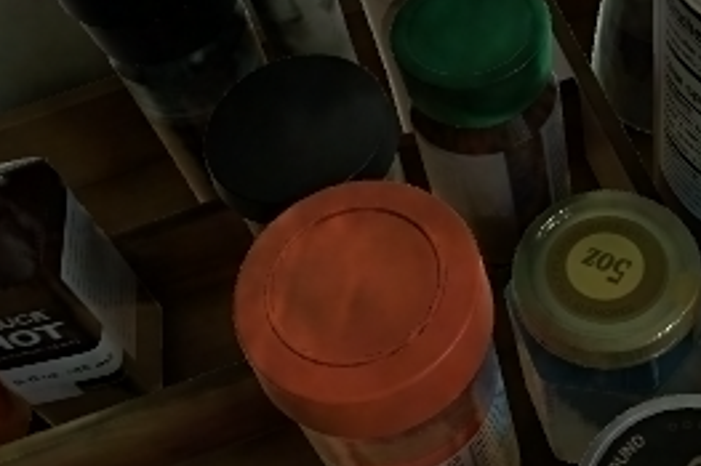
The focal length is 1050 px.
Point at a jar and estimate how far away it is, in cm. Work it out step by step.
Location: (433, 438)
Endpoints: (267, 394), (492, 312)
Size in the image = √((492 - 267)² + (394 - 312)²) = 239 px
Actual size ≈ 5.1 cm
Depth = focal length · actual size / size in the image = 1050 · 5.1 / 239 = 22.4 cm
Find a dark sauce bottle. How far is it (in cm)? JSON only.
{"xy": [57, 272], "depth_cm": 28.5}
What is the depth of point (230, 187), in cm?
26.2
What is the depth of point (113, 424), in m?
0.302
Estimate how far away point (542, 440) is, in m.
0.318
